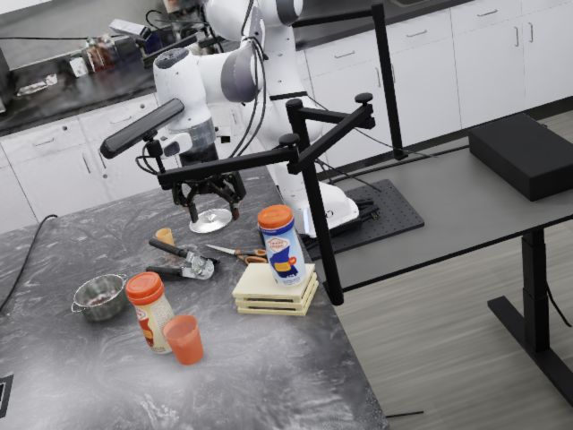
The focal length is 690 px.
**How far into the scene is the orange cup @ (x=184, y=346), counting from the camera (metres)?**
1.40

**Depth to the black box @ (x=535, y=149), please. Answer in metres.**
2.04

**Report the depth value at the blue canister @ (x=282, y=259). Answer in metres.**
1.45

